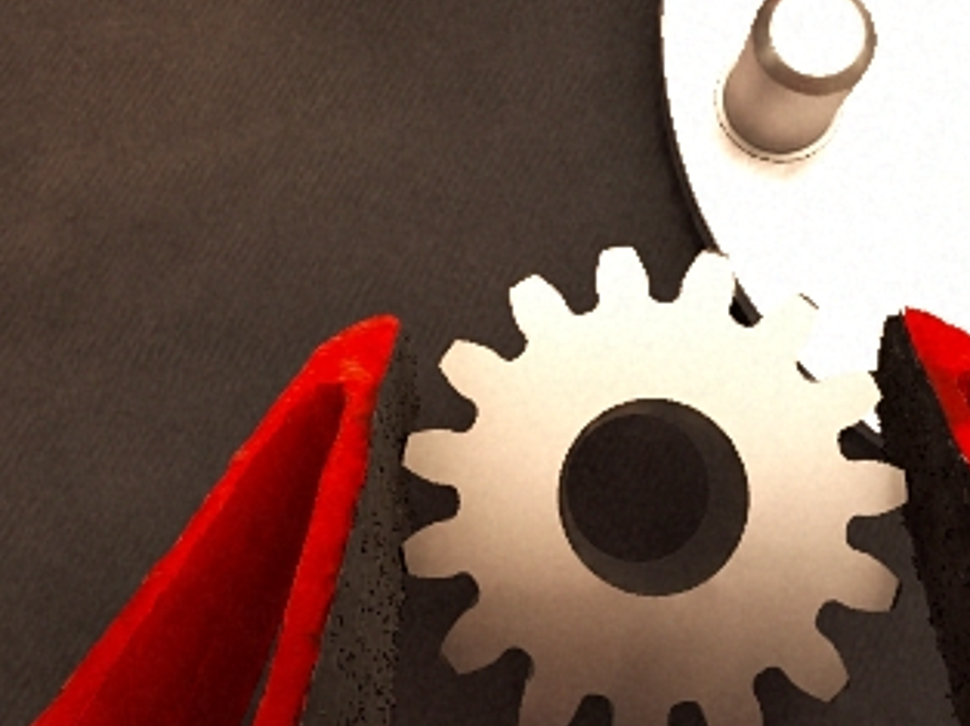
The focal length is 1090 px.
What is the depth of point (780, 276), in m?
0.143
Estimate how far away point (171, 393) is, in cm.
14.8
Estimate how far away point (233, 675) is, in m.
0.079
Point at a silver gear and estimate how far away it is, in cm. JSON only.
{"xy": [742, 557], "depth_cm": 8.8}
